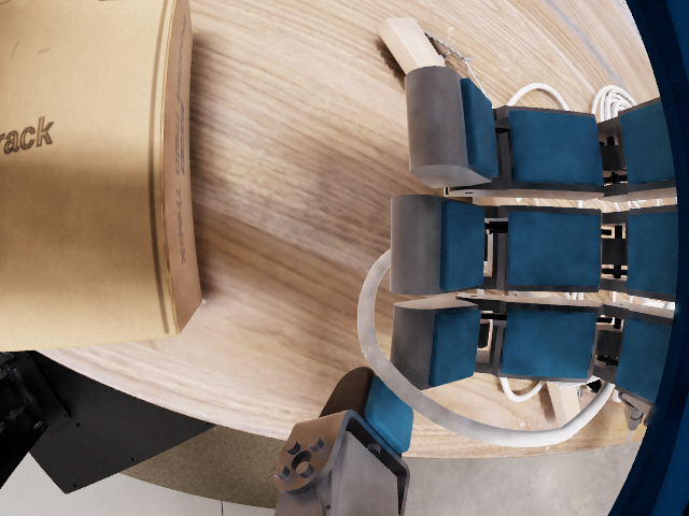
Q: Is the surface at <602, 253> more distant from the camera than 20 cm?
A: no
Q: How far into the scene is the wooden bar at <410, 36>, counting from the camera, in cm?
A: 16.0 cm
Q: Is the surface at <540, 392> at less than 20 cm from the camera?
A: no
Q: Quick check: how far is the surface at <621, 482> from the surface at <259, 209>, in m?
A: 0.919 m
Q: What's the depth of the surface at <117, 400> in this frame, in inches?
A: 21.4 in
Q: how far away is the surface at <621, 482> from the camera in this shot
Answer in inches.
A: 17.8 in
